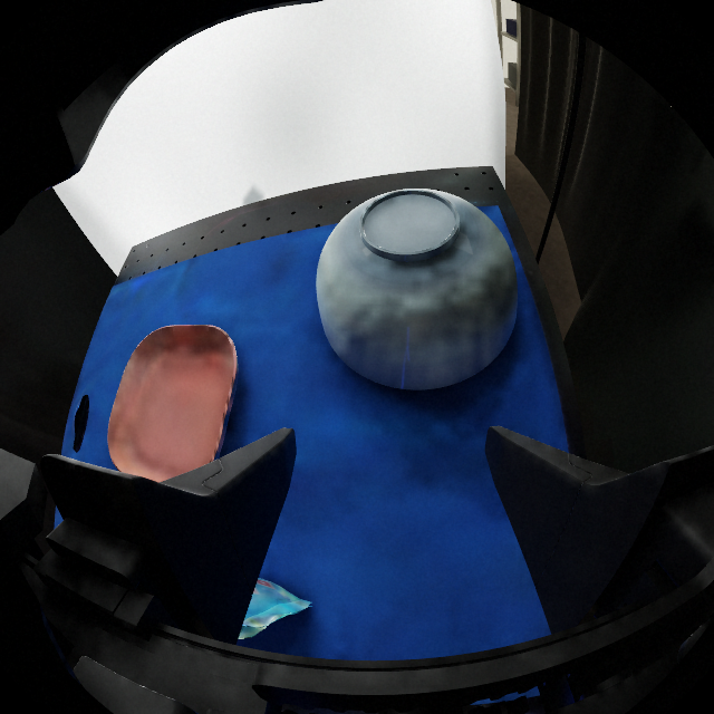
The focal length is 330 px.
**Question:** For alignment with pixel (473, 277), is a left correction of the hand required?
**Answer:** no

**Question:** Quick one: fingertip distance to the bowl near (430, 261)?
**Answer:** 0.098 meters

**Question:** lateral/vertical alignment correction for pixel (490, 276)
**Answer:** 0.057 meters to the right, then 0.058 meters up

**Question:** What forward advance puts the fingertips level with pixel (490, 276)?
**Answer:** 0.072 meters

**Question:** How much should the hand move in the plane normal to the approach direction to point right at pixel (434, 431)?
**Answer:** 0.032 meters to the right, then 0.035 meters down

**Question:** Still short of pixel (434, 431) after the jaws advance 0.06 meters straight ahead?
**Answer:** yes

